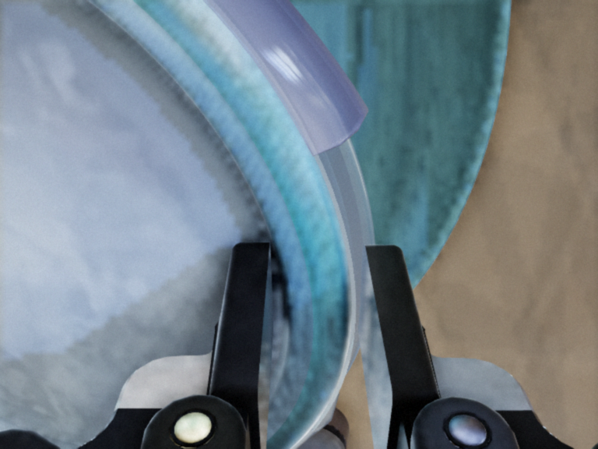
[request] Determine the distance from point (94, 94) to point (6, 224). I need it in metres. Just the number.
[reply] 0.044
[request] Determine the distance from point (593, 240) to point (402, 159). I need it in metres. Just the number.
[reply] 0.060
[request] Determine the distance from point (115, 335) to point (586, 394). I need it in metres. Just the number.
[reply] 0.151
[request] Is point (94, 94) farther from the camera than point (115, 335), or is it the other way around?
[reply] point (115, 335)
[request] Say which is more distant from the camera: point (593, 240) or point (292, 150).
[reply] point (593, 240)
